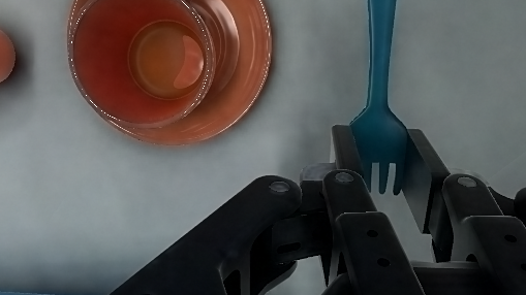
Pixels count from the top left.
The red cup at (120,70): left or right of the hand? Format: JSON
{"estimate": "left"}
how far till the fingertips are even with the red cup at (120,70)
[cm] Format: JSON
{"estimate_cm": 5.4}
